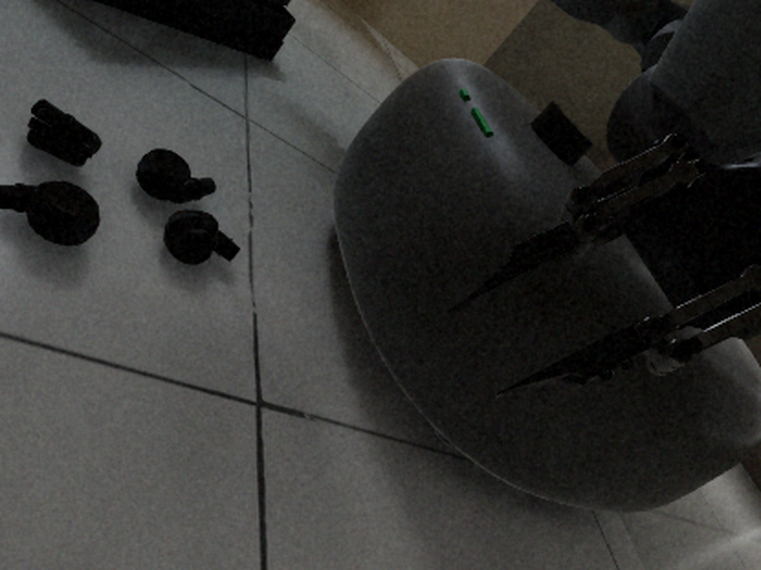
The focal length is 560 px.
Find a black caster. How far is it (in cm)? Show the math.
Location: (54, 222)
Endpoints: (31, 225), (57, 179)
Apparent span = sqrt((57 - 31)^2 + (225 - 179)^2) = 53 px
Actual span ≈ 3.5 cm
Depth = focal length * actual span / apparent span = 560 * 3.5 / 53 = 37.0 cm
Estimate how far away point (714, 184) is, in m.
0.238
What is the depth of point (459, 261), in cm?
45.4
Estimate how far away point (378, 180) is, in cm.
54.7
